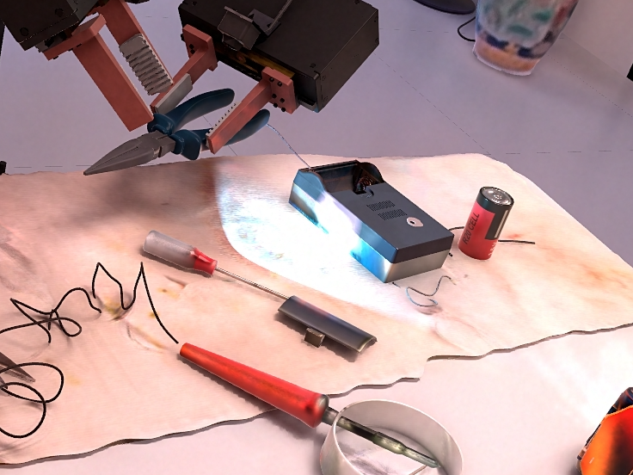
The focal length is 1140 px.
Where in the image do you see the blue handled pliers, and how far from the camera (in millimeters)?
(188, 141), 871 millimeters

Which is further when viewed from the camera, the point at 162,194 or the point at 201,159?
the point at 201,159

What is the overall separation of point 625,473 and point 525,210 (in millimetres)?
392

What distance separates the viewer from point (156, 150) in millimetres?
853

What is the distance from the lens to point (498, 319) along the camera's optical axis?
3.021 ft

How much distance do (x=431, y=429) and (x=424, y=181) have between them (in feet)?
1.279

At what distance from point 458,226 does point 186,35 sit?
0.304 meters

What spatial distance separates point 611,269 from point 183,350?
1.531 ft

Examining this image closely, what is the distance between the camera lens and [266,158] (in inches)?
41.10

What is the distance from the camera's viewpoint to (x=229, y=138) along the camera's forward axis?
2.921 ft

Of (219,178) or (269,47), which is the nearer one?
(269,47)

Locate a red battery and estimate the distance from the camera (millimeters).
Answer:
(480, 233), 982 millimeters

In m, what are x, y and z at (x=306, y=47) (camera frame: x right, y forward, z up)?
(-0.008, 0.895, 0.149)

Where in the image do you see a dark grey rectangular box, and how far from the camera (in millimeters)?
[376,236], 915 millimeters

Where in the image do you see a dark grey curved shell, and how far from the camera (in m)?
(307, 312), 0.831 m

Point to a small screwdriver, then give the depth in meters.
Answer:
(181, 256), 0.847 meters

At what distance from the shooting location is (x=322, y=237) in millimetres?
953

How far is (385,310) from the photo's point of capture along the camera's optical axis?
2.905 feet

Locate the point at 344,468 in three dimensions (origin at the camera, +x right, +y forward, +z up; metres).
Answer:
(0.017, 0.691, -0.140)

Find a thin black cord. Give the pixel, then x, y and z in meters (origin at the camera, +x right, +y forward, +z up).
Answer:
(44, 404), at (-0.152, 0.637, -0.093)

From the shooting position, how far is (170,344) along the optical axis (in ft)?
2.538

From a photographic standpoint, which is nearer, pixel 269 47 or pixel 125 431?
pixel 125 431

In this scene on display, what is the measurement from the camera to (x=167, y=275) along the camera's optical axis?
2.759 feet
